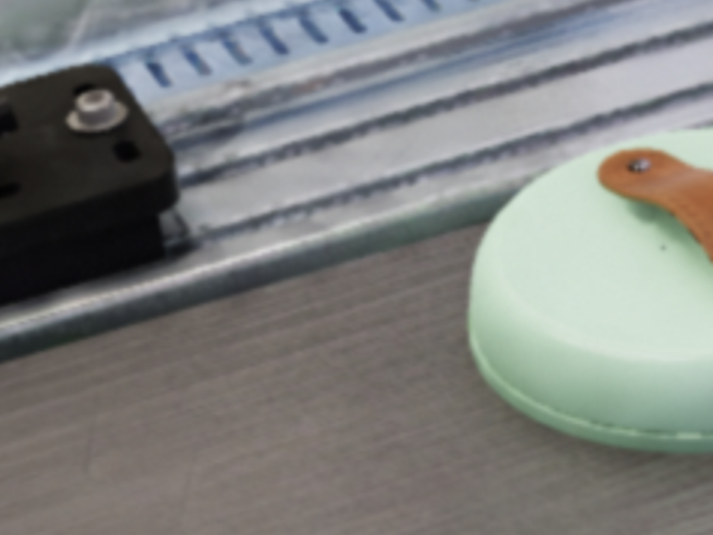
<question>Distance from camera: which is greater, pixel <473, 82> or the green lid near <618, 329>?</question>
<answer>pixel <473, 82></answer>
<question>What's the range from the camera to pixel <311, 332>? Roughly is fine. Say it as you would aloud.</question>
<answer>eighty-three centimetres</answer>
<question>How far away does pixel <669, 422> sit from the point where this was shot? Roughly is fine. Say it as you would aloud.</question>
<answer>seventy-seven centimetres</answer>
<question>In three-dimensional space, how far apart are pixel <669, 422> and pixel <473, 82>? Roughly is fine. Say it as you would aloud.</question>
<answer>eighteen centimetres</answer>
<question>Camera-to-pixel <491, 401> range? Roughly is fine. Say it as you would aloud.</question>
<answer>eighty centimetres</answer>
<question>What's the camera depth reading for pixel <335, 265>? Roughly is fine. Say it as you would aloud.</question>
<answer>eighty-eight centimetres</answer>
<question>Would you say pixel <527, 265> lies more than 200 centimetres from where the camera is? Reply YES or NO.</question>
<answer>NO</answer>
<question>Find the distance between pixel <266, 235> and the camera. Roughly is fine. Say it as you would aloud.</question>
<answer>eighty-eight centimetres</answer>
